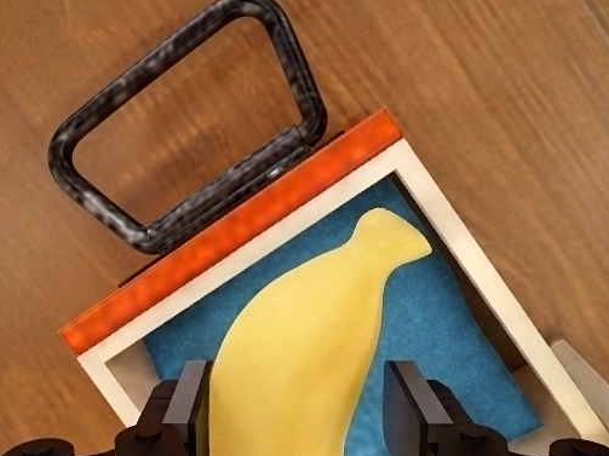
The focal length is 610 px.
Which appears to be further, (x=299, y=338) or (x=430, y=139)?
(x=430, y=139)

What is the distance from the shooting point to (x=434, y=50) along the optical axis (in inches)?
9.27

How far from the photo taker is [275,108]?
24.4 centimetres

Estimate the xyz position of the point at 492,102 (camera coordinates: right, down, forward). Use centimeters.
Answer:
(7.2, -4.9, 23.7)

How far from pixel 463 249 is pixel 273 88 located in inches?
4.55

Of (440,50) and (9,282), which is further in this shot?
(9,282)

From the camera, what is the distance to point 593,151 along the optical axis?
237mm

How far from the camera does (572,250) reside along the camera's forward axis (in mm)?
244

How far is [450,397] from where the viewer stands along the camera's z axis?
0.469 ft

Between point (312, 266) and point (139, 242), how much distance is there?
0.090 meters

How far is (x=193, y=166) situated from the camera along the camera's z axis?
0.250 meters

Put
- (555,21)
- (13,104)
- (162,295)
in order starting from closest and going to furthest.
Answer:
(162,295)
(555,21)
(13,104)

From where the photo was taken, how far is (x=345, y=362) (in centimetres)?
13.4

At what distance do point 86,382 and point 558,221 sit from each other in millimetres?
212

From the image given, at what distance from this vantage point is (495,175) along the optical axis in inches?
9.50

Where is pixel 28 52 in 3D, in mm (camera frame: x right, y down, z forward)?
(-116, -74, 248)

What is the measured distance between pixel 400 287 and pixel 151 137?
120 mm

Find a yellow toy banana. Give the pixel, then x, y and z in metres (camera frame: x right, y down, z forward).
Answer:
[314,348], at (0.002, 0.026, 0.131)

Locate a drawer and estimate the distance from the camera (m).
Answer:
(188, 260), 0.167 m
